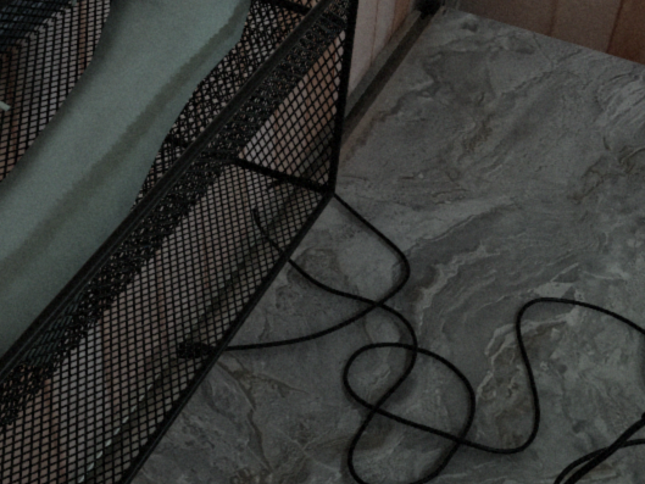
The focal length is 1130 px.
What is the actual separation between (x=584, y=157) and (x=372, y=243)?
26.1 cm

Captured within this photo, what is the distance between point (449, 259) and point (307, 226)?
407mm

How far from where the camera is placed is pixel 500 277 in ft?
3.04

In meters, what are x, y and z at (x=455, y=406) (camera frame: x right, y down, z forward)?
(0.096, 0.119, 0.813)

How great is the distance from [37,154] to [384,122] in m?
0.71

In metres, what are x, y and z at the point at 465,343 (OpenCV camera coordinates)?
(0.109, 0.077, 0.863)

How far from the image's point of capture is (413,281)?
0.91 metres

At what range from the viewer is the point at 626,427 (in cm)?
81.7

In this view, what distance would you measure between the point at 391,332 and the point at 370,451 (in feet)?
0.39

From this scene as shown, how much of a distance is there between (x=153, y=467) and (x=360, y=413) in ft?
0.49

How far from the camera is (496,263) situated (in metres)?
0.94

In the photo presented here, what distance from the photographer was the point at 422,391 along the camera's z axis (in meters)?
0.82

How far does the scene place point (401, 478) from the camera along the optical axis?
0.76 meters

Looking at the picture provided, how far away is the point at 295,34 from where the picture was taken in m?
0.43

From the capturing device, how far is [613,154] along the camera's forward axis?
3.553 ft

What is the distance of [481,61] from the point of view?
3.892 ft

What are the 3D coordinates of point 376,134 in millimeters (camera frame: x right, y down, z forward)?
(51, -101, 1061)
